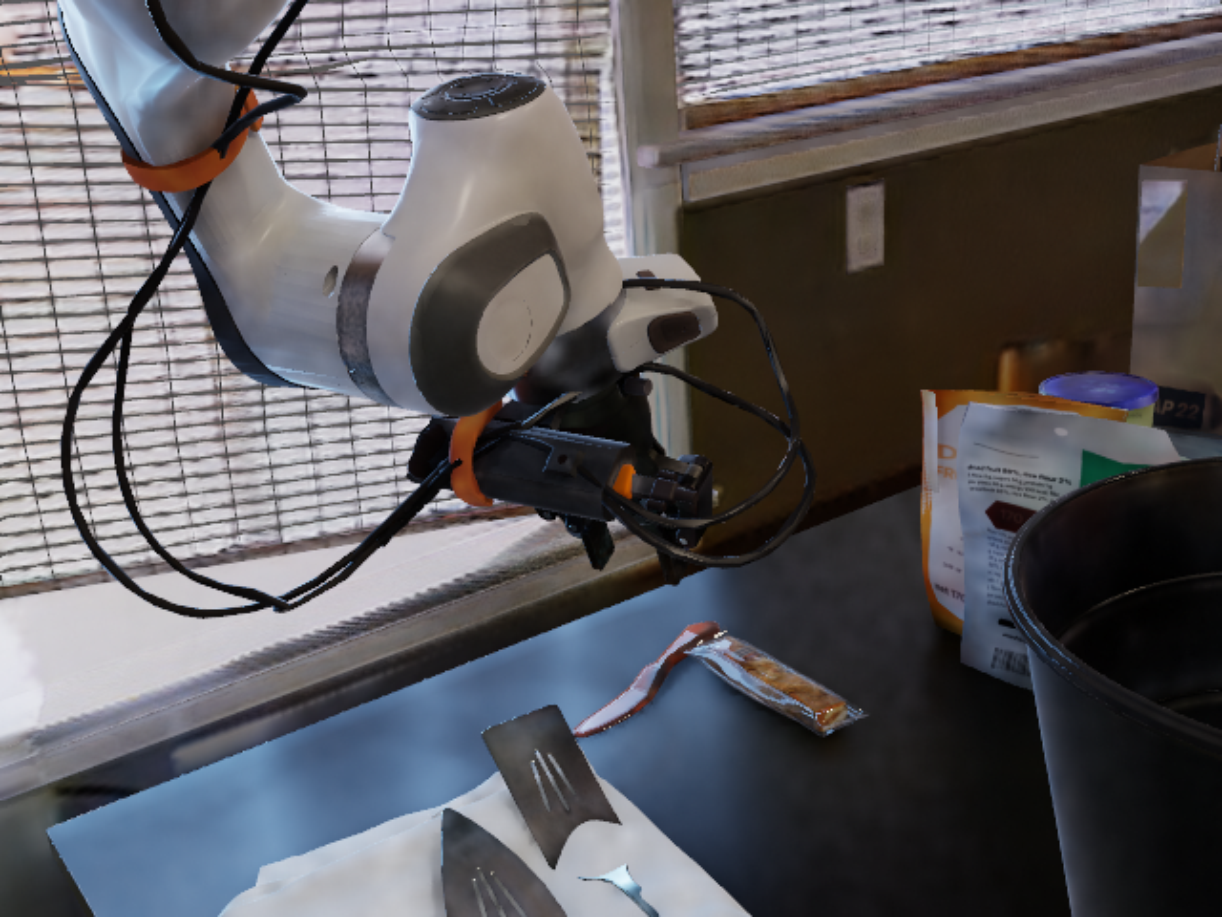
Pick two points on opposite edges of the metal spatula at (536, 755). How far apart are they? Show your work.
True span ≈ 7.9 cm
Edges: (515, 716), (576, 828)
Apparent span = √((576 - 515)² + (828 - 716)²) = 128 px
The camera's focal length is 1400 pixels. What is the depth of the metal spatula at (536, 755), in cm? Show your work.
Distance from the camera = focal length · true span / apparent span = 1400 · 7.9 / 128 = 86.4 cm
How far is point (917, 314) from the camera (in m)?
2.096
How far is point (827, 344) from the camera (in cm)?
200.3
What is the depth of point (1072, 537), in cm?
62.2
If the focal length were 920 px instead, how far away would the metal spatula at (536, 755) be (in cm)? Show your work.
Distance from the camera = focal length · true span / apparent span = 920 · 7.9 / 128 = 56.8 cm
